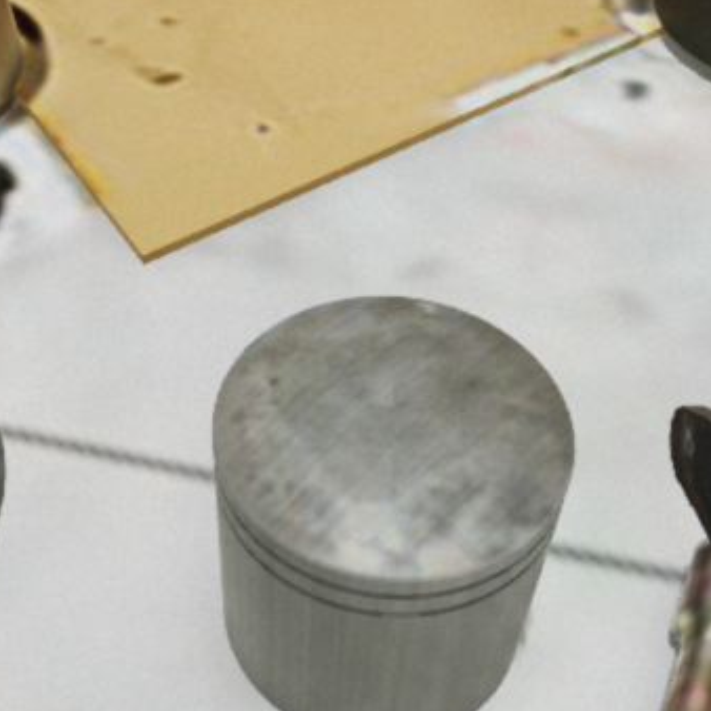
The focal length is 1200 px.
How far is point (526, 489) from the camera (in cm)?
17.0
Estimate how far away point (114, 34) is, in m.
0.339
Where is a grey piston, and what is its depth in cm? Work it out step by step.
Location: (379, 608)
Endpoints: (217, 520), (557, 520)
Span in pixels = 557 - 217 = 340 px
Real span ≈ 5.0 cm
Distance = focal length · real span / span in pixels = 1200 · 5.0 / 340 = 17.6 cm
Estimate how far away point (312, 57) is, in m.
0.328
